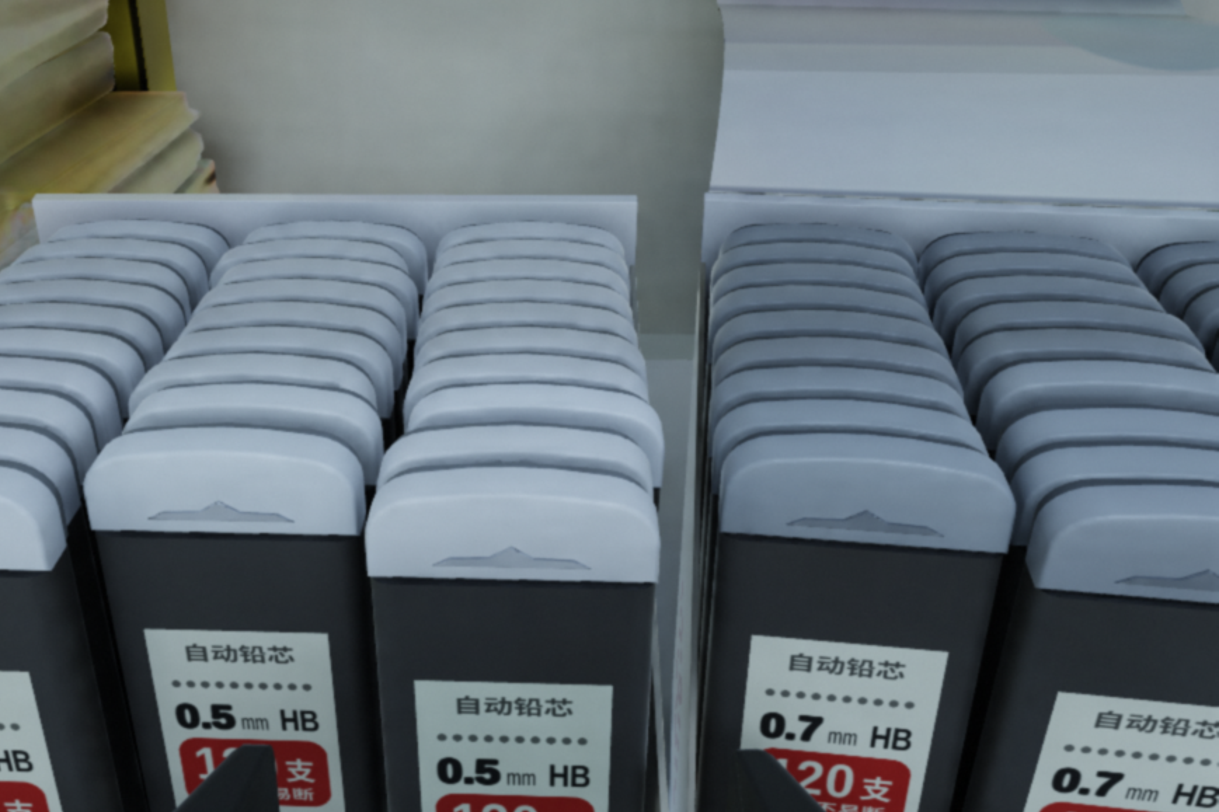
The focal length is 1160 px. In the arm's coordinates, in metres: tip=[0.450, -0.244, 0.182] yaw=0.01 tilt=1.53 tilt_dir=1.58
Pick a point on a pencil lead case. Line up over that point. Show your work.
Pencil lead case: at (540, 690)
Going straight down, the gripper lands: below the picture
Offset right in the picture ≈ 0.004 m
Offset up in the picture ≈ 0.030 m
Picture right, in the arm's axes = (cos(yaw), sin(yaw)) = (cos(0.01), sin(0.01)) = (1.000, 0.010)
Picture up, in the arm's axes = (-sin(yaw), cos(yaw)) = (-0.010, 1.000)
Move = offset right × picture right + offset up × picture up = 0.004 × (1.000, 0.010) + 0.030 × (-0.010, 1.000) = (0.004, 0.030) m
Target = tip + move = (0.450, -0.244) + (0.004, 0.030) = (0.454, -0.214) m
Length of the move = √(0.004² + 0.030²) = 0.030 m
Lined up before moving (within 0.02 m)? 0.030 ≥ 0.02, so no
